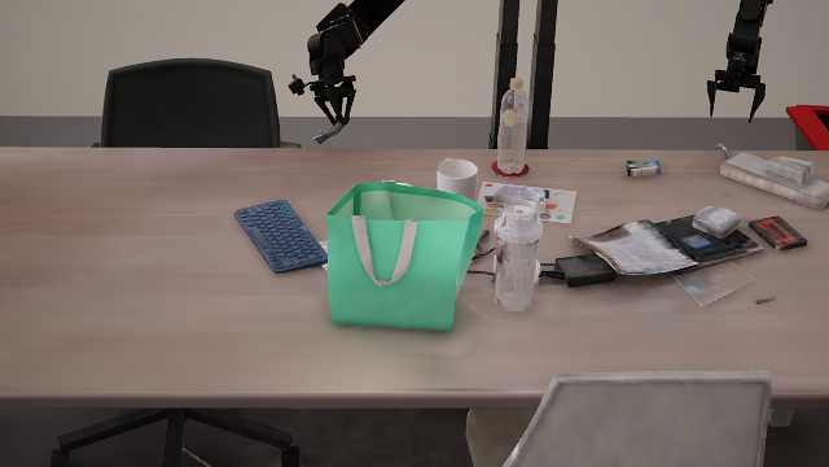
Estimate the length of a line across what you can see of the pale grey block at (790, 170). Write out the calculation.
Actual size ≈ 10.5 cm
Edges: (765, 164), (811, 175)
Size in the image = √((811 - 765)² + (175 - 164)²) = 47 px
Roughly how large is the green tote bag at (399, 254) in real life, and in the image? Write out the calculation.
Actual size ≈ 27.5 cm
Edges: (327, 250), (471, 258)
Size in the image = √((471 - 327)² + (258 - 250)²) = 144 px
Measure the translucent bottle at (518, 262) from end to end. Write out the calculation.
Actual size ≈ 21.5 cm
Edges: (518, 204), (518, 311)
Size in the image = 311 - 204 = 107 px
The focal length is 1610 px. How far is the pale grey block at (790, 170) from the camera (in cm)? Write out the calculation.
Depth = focal length · actual size / size in the image = 1610 · 10.5 / 47 = 359.7 cm
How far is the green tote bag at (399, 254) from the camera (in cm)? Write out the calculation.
Depth = focal length · actual size / size in the image = 1610 · 27.5 / 144 = 307.5 cm
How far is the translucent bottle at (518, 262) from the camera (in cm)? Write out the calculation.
Depth = focal length · actual size / size in the image = 1610 · 21.5 / 107 = 323.5 cm
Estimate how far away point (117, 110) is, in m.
3.861
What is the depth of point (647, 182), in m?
3.673
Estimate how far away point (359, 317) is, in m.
3.104
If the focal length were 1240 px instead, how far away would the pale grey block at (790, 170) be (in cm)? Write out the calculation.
Depth = focal length · actual size / size in the image = 1240 · 10.5 / 47 = 277.0 cm
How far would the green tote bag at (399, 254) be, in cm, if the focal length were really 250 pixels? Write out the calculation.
Depth = focal length · actual size / size in the image = 250 · 27.5 / 144 = 47.7 cm
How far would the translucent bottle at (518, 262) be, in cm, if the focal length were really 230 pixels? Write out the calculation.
Depth = focal length · actual size / size in the image = 230 · 21.5 / 107 = 46.2 cm
